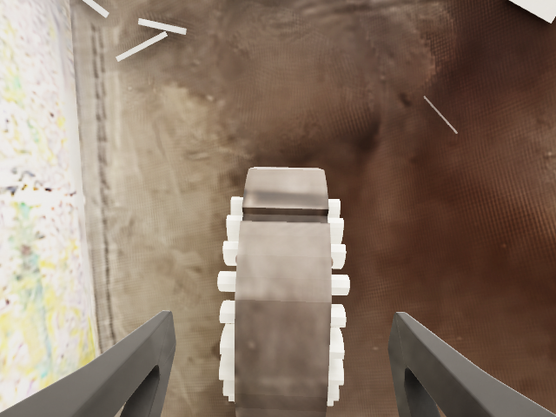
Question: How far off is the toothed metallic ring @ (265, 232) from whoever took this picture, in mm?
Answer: 110 mm

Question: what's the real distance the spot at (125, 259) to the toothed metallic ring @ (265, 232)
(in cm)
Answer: 12.6 cm

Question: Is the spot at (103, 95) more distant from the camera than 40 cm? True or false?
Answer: False

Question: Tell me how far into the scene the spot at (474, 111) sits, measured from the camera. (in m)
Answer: 0.192 m

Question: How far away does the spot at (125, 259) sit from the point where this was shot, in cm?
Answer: 20.6 cm

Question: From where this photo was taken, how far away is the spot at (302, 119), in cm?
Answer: 19.4 cm

